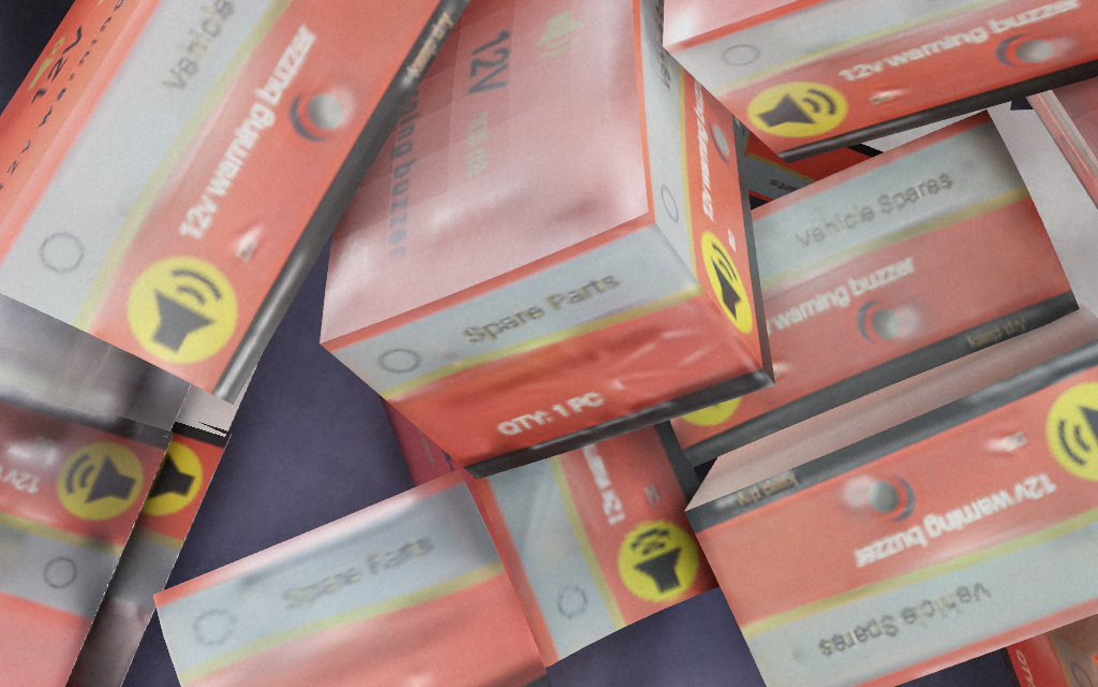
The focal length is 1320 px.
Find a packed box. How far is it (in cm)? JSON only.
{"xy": [939, 276], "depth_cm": 25.0}
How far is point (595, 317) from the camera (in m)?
0.192
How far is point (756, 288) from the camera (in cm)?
21.3
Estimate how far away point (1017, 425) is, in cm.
22.1
